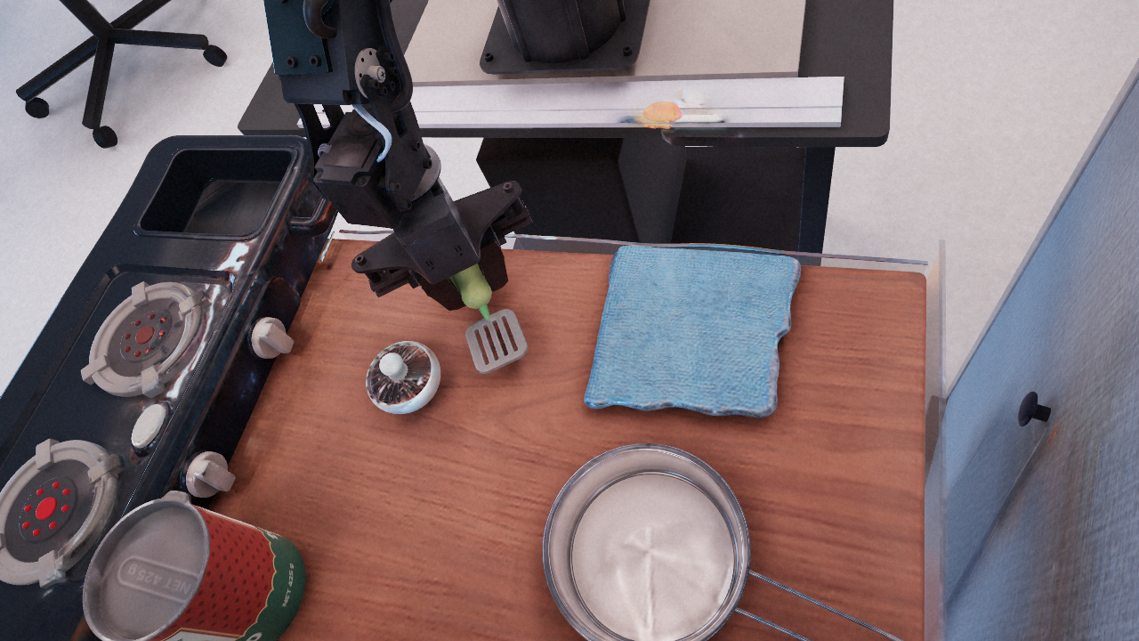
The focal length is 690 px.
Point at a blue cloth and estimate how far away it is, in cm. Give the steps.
Location: (724, 361)
Edges: (599, 325), (781, 337)
Span in the image = √((781 - 599)² + (337 - 325)²) = 182 px
Real span ≈ 10.2 cm
Distance from the camera = focal length · real span / span in the image = 690 · 10.2 / 182 = 38.7 cm
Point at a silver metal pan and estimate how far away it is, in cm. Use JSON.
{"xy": [664, 557], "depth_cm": 34.6}
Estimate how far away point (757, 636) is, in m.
0.321
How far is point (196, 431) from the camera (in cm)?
40.9
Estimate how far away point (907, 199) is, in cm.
122.3
